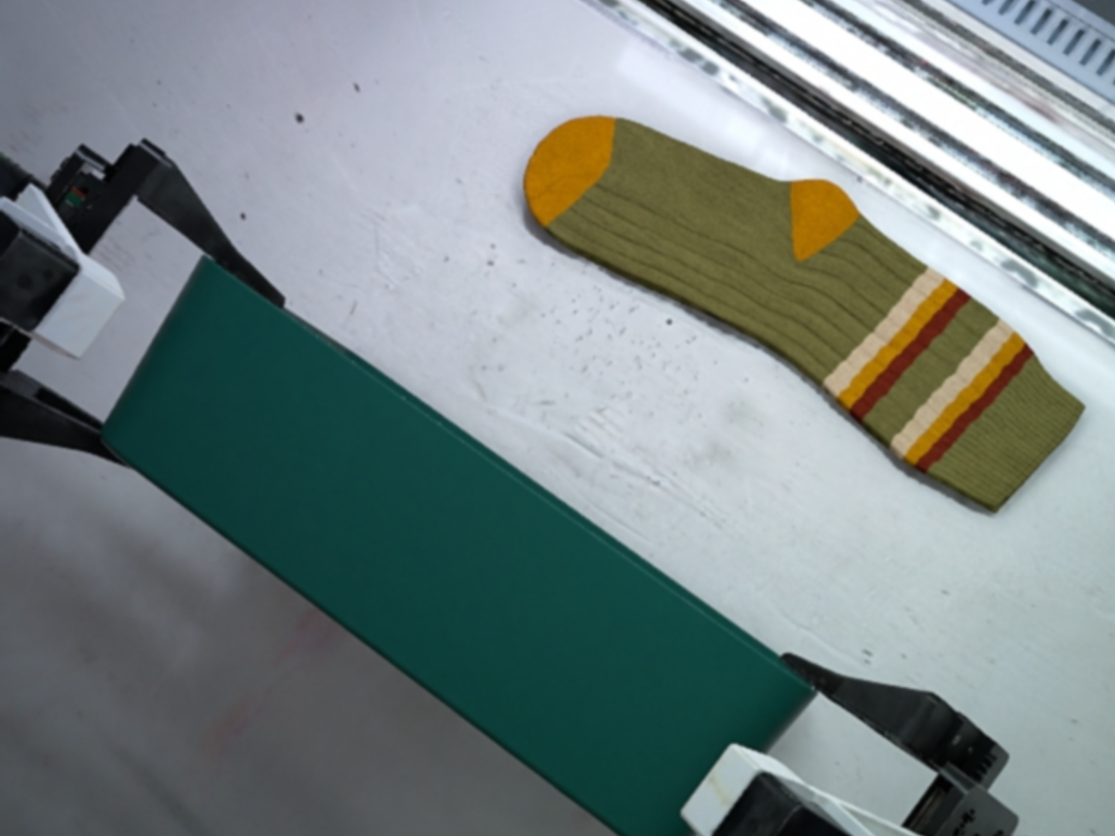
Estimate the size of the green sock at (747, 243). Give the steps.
Physical size ≈ 32.5 cm
Endpoints: (561, 124), (1060, 444)
Size in the image = √((1060 − 561)² + (444 − 124)²) = 593 px
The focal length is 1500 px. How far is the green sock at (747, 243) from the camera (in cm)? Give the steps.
Depth = focal length × physical size / size in the image = 1500 × 32.5 / 593 = 82.2 cm
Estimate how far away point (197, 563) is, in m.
0.808
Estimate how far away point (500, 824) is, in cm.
76.6
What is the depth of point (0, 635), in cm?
80.4
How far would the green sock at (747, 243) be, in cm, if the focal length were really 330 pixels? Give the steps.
Depth = focal length × physical size / size in the image = 330 × 32.5 / 593 = 18.1 cm
